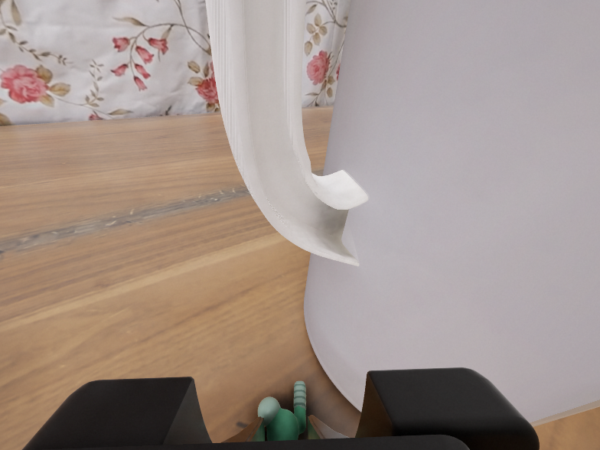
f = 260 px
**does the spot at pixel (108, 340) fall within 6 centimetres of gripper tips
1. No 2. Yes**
1.

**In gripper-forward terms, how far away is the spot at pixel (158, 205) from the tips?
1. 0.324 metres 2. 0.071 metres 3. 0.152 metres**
3.

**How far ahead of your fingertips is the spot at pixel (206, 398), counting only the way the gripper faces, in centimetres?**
1.4 centimetres.

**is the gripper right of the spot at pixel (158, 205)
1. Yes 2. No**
1.

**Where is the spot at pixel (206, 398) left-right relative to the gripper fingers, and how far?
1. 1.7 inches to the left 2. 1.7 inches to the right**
1.

